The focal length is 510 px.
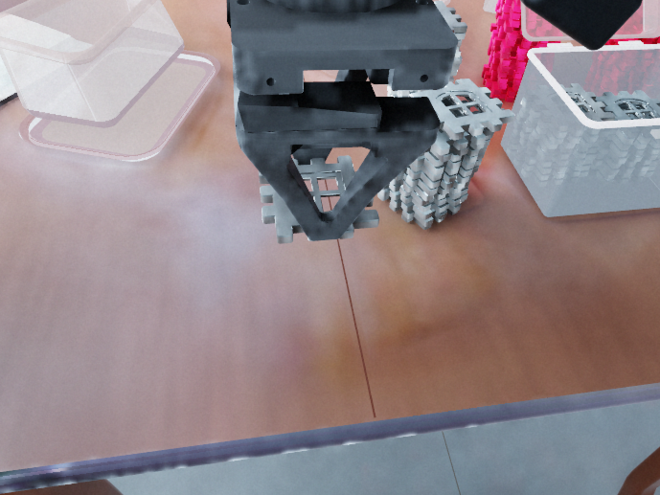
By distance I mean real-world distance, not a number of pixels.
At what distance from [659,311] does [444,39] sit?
27.9 cm

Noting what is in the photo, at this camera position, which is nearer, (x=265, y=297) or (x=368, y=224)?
(x=368, y=224)

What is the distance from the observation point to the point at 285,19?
0.150 m

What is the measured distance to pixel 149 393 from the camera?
280mm

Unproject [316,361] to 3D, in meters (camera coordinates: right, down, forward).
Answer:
(-0.008, 0.067, 0.296)

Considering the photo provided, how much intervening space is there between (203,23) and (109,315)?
0.391 metres

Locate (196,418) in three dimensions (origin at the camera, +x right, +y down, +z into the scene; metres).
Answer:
(-0.071, 0.091, 0.271)

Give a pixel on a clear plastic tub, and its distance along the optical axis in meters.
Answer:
(78, 34), 0.488 meters

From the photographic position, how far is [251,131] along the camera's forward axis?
0.158 meters

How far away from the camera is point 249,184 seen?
397mm

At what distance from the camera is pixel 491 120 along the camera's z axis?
1.037ft

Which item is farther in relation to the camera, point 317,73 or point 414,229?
point 317,73

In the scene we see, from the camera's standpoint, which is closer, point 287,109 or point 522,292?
point 287,109

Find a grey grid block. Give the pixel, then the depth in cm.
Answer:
[492,108], 32.5 cm

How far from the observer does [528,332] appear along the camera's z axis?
315 millimetres

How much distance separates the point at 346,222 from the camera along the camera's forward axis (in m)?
0.219

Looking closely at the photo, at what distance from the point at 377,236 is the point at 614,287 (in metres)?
0.165

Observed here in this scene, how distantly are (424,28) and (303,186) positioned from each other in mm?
73

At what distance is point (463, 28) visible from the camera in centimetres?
40.3
